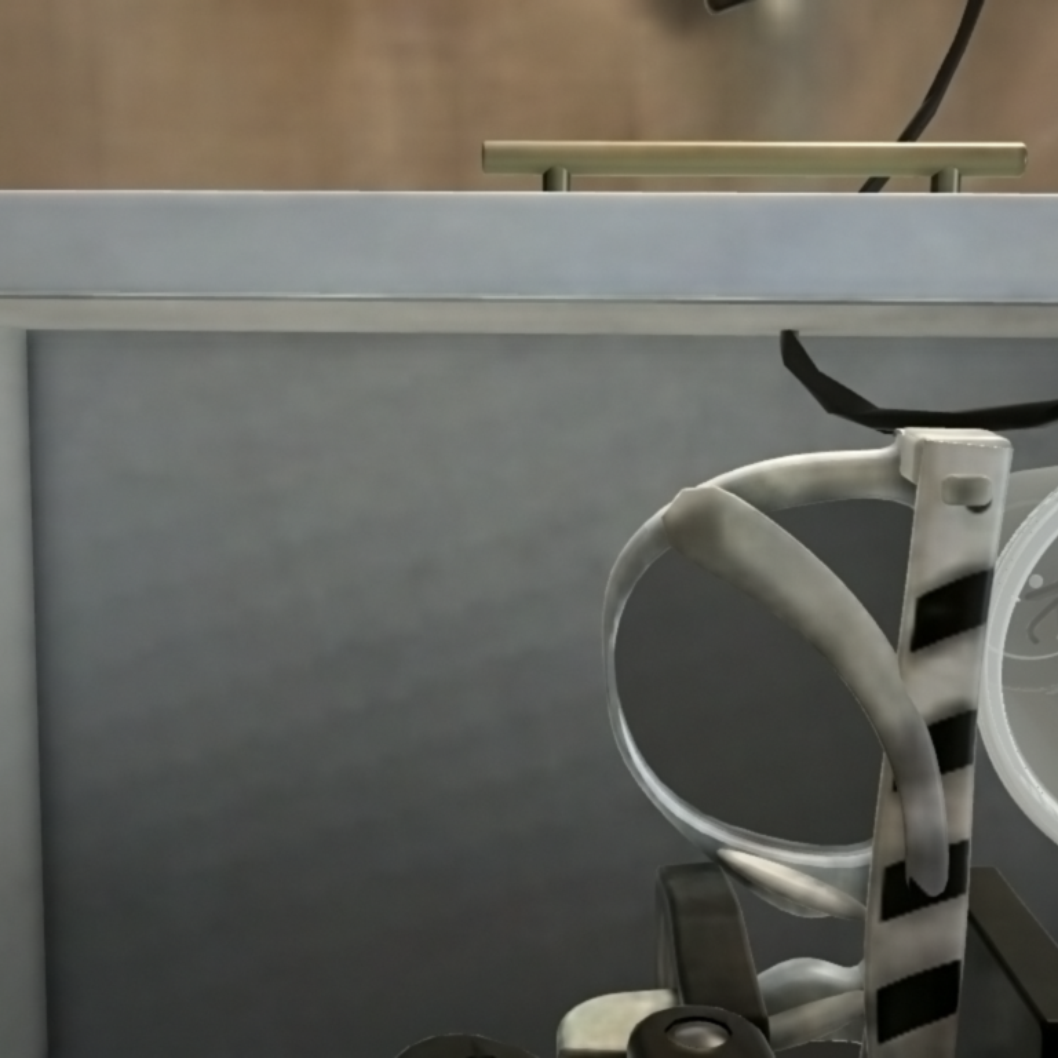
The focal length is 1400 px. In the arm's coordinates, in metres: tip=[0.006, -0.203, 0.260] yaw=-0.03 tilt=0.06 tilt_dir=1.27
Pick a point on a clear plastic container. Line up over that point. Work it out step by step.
Clear plastic container: pixel (1027, 498)
Where the gripper would land: (628, 552)
Offset right in the picture ≈ 0.104 m
Offset up in the picture ≈ 0.027 m
Picture right, in the arm's axes = (cos(yaw), sin(yaw)) = (cos(-0.03), sin(-0.03)) = (1.000, -0.030)
Picture up, in the arm's axes = (-sin(yaw), cos(yaw)) = (0.030, 1.000)
Move = offset right × picture right + offset up × picture up = 0.104 × (1.000, -0.030) + 0.027 × (0.030, 1.000) = (0.105, 0.024) m
Target = tip + move = (0.006, -0.203) + (0.105, 0.024) = (0.111, -0.179) m
Length of the move = √(0.105² + 0.024²) = 0.108 m
Lined up to begin with (within 0.02 m)? 0.108 ≥ 0.02, so no
